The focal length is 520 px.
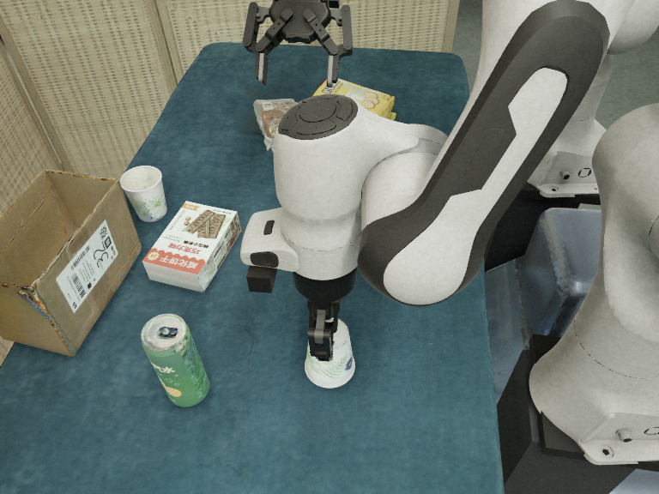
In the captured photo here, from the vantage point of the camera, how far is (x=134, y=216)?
0.979 meters

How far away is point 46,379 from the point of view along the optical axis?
74.7 cm

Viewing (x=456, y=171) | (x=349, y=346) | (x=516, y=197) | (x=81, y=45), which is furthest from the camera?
(x=81, y=45)

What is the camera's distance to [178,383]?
0.662 meters

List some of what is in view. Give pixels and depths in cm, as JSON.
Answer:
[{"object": "green drink can", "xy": [164, 354], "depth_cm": 61.3}, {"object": "brown cardboard box", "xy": [75, 262], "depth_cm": 74.0}]

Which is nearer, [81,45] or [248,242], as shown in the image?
[248,242]

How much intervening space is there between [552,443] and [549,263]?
325 millimetres

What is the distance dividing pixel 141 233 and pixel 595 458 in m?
0.786

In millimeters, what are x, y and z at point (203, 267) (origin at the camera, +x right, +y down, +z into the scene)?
(-200, 32, 831)

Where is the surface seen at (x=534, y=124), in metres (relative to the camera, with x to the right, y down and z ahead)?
(0.132, -0.079, 0.337)

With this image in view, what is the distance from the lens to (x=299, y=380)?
2.427ft

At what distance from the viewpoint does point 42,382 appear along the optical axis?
74.4cm

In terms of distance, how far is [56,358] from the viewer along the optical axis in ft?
2.526

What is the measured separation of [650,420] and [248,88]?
42.14 inches

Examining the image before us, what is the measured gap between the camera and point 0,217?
29.80 inches

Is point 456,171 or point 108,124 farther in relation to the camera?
point 108,124

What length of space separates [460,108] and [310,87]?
1.205ft

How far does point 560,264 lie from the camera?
851 millimetres
